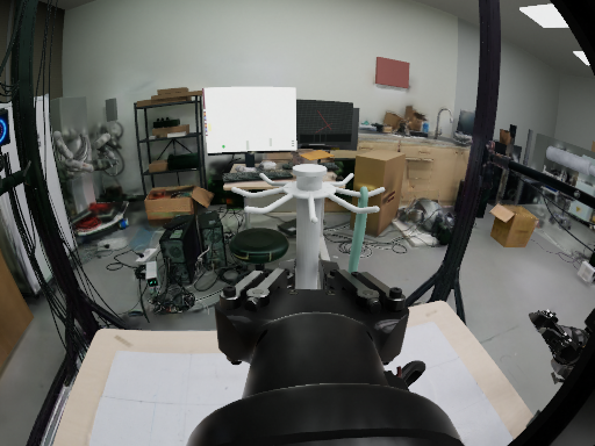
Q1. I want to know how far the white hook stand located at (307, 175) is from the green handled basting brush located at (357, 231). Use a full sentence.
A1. The green handled basting brush located at (357, 231) lies at a distance from the white hook stand located at (307, 175) of about 61 millimeters.

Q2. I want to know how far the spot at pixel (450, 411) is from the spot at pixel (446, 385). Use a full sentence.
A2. The spot at pixel (446, 385) lies at a distance from the spot at pixel (450, 411) of about 67 millimeters.

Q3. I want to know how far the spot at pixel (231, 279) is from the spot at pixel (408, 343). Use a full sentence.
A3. The spot at pixel (408, 343) lies at a distance from the spot at pixel (231, 279) of about 1413 millimeters.

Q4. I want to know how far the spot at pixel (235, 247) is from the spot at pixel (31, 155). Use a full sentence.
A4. The spot at pixel (31, 155) lies at a distance from the spot at pixel (235, 247) of about 1091 millimeters.

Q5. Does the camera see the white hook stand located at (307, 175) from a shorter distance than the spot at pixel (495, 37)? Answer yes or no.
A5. yes

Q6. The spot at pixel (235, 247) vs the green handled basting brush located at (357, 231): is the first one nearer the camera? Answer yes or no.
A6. no

